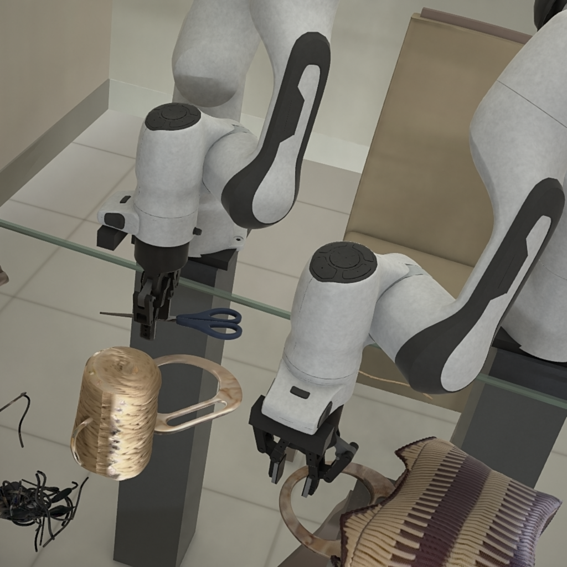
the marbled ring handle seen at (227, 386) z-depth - 129.3 cm
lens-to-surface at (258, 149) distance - 115.7 cm
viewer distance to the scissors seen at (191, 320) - 139.6 cm
